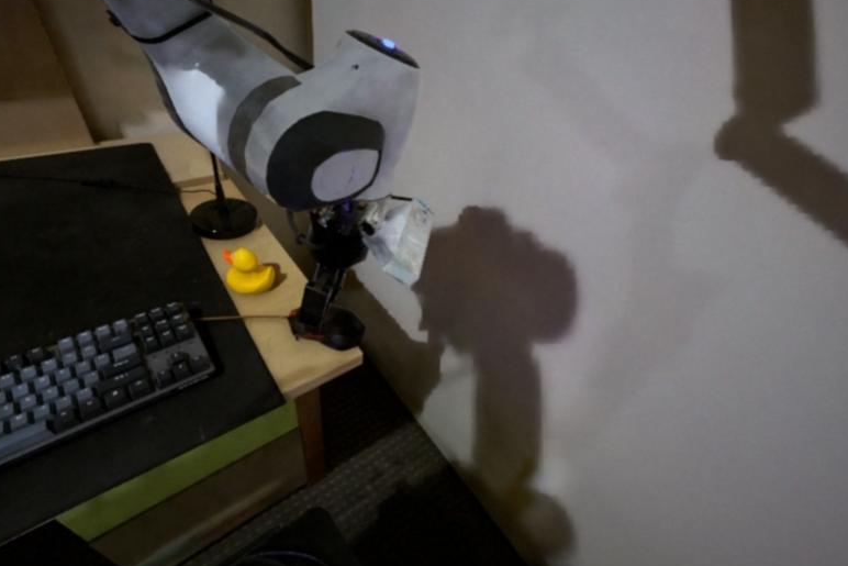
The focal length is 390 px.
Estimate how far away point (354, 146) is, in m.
0.300
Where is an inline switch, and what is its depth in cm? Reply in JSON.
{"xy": [91, 180], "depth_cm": 76.2}
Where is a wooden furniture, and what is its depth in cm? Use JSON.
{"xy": [222, 496], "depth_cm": 87.3}
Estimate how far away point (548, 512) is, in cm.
90.3
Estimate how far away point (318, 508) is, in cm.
44.7
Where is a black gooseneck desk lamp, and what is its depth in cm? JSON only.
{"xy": [205, 215], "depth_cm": 73.7}
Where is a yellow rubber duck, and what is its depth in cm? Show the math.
Location: (246, 264)
Endpoints: (227, 273), (273, 268)
Apparent size = sqrt((273 - 227)**2 + (273 - 268)**2) = 46 px
Real size ~ 7.3 cm
Depth = focal length * real size / apparent size = 390 * 7.3 / 46 = 61.9 cm
